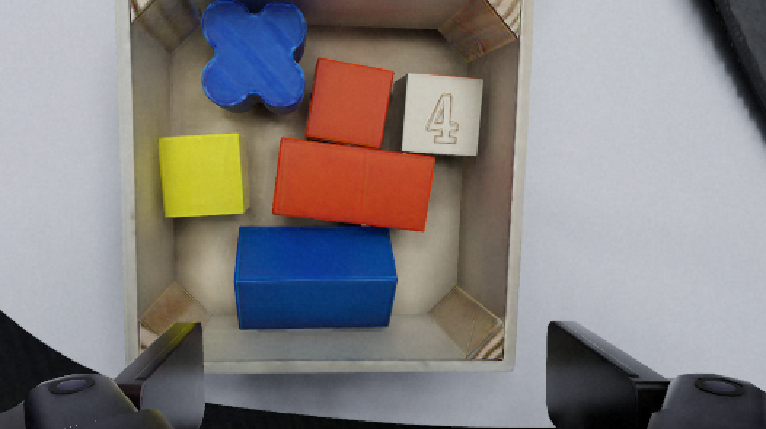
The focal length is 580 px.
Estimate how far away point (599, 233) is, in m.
0.262
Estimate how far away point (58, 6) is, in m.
0.230
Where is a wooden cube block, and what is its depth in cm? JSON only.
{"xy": [449, 124], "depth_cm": 21.5}
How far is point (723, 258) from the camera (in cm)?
26.9
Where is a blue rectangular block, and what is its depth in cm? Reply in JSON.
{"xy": [273, 281], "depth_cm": 20.6}
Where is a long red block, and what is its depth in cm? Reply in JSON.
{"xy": [358, 176], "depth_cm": 21.6}
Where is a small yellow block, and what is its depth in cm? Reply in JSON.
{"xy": [187, 191], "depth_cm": 21.1}
